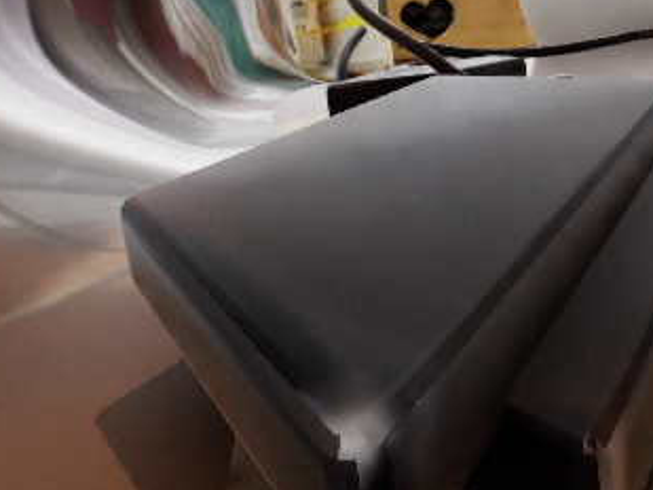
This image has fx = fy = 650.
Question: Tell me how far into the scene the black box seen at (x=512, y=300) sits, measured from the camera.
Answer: 44 millimetres

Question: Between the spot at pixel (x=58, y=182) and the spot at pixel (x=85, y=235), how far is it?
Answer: 32 millimetres

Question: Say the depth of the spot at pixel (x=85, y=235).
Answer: 123 millimetres

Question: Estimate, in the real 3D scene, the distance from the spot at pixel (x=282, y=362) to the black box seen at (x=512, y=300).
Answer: 17 millimetres

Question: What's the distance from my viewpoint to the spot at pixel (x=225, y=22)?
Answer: 421 millimetres

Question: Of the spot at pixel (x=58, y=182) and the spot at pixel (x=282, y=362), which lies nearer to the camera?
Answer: the spot at pixel (x=282, y=362)

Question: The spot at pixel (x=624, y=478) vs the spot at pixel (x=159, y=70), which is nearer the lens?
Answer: the spot at pixel (x=624, y=478)

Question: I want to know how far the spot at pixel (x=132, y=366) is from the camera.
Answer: 74 millimetres

